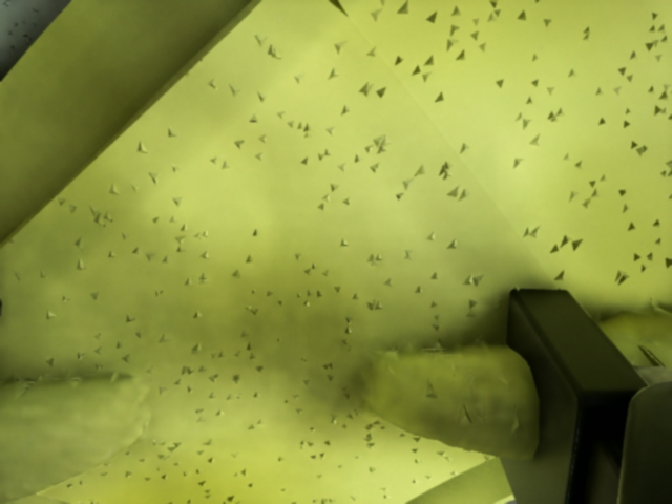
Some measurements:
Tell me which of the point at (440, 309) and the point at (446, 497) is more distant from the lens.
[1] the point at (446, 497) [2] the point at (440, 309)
[1] the point at (446, 497)
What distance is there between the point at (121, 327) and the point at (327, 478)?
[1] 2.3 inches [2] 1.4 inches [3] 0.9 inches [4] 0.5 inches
[2] 1.4 inches
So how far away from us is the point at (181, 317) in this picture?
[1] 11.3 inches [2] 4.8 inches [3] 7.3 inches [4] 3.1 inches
[4] 3.1 inches
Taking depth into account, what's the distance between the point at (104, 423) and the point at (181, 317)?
0.5 inches
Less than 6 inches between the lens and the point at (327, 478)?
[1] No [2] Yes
[2] Yes
